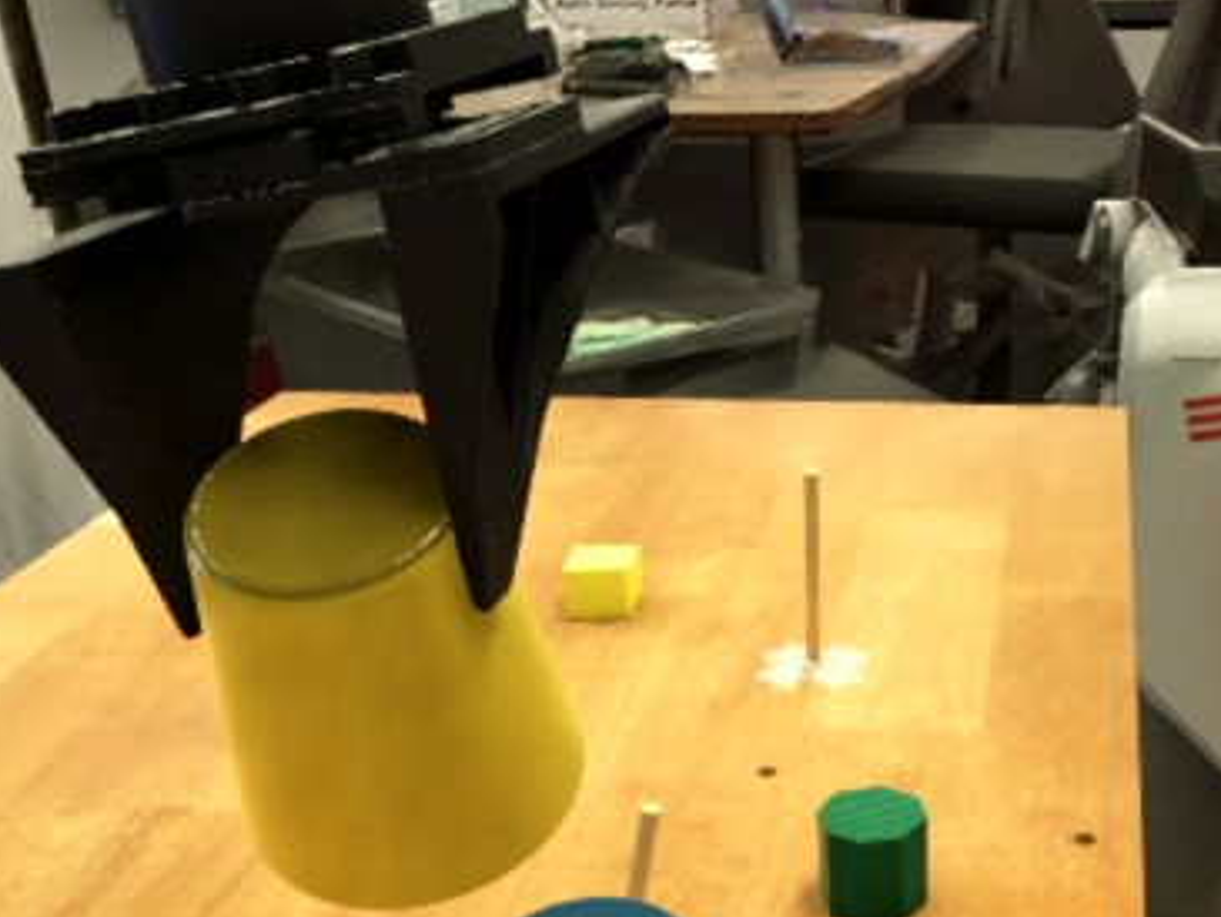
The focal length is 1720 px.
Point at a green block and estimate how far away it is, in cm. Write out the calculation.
Location: (891, 845)
Opposite edges: (820, 858), (926, 858)
Size in pixels = 926 - 820 = 106 px
True size ~ 3.7 cm
Distance = focal length * true size / size in pixels = 1720 * 3.7 / 106 = 60.0 cm
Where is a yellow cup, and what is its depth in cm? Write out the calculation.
Location: (342, 721)
Opposite edges: (332, 408), (442, 903)
Size in pixels = sqrt((442 - 332)**2 + (903 - 408)**2) = 507 px
True size ~ 10.4 cm
Distance = focal length * true size / size in pixels = 1720 * 10.4 / 507 = 35.3 cm
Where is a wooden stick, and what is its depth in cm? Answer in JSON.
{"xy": [791, 674], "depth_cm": 77.9}
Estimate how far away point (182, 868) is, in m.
0.653
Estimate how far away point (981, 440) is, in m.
1.076
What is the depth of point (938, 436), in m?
1.085
